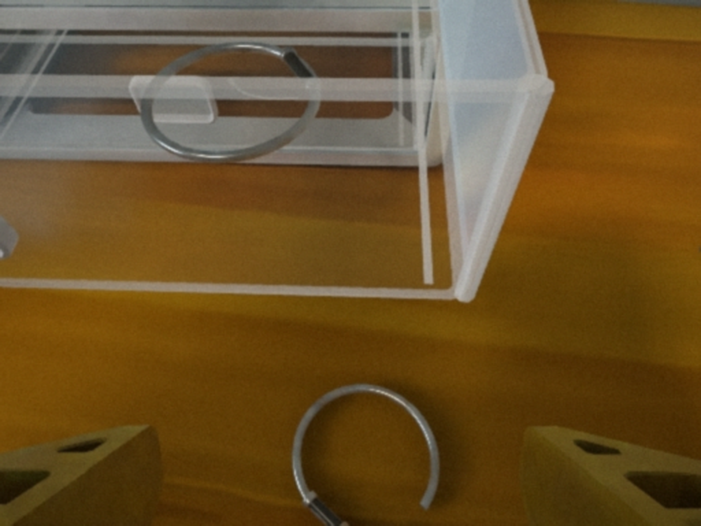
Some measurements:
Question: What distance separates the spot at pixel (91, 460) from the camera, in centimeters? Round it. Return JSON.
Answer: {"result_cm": 7}

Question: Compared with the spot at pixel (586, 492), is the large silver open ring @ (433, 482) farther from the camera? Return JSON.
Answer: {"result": true}

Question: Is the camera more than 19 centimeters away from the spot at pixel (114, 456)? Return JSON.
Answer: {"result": false}

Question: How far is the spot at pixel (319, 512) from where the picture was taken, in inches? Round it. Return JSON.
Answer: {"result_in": 6}

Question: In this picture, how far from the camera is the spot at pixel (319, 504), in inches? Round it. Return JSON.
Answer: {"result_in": 6}

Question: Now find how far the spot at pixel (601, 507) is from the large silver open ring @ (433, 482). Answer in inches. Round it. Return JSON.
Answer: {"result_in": 4}

